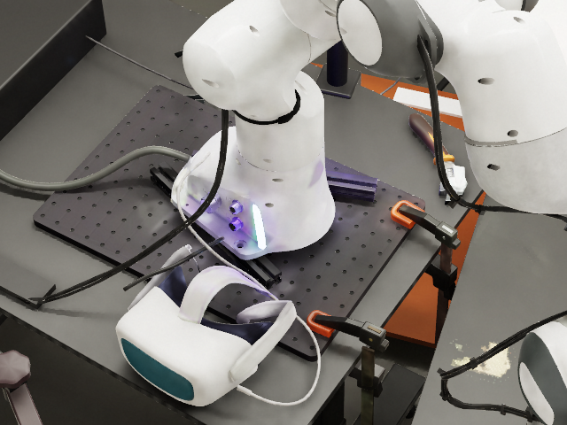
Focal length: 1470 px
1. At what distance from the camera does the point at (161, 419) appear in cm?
271 centimetres
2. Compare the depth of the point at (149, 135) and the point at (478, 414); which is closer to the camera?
the point at (478, 414)
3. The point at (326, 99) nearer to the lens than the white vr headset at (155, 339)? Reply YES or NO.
NO
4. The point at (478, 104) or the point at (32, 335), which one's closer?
the point at (478, 104)
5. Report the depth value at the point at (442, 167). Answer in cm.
139 centimetres
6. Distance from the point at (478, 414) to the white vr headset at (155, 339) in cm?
41 centimetres
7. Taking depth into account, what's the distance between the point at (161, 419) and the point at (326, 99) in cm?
81 centimetres
